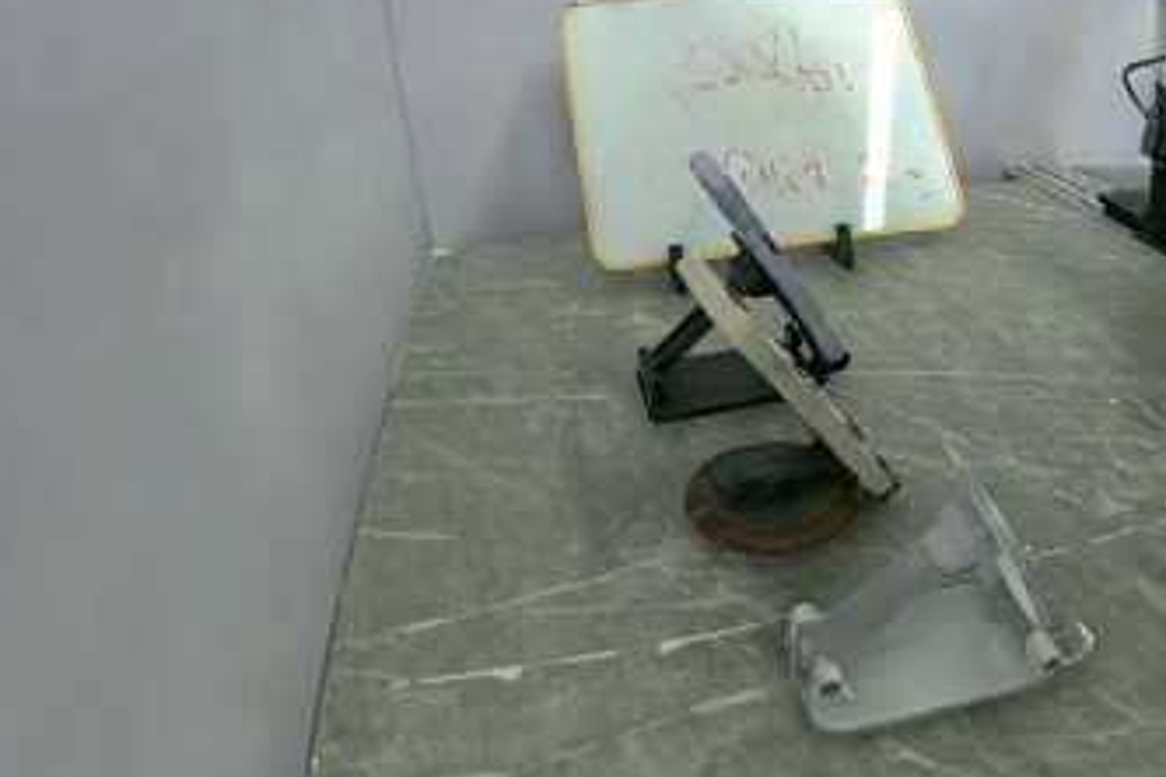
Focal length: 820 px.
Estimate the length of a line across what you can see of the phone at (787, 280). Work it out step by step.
Physical size ≈ 15.6 cm
Opposite edges: (696, 154), (842, 356)
Size in the image = √((842 − 696)² + (356 − 154)²) = 249 px
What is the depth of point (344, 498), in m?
0.472
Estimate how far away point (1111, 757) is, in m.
0.277
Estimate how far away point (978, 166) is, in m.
0.983
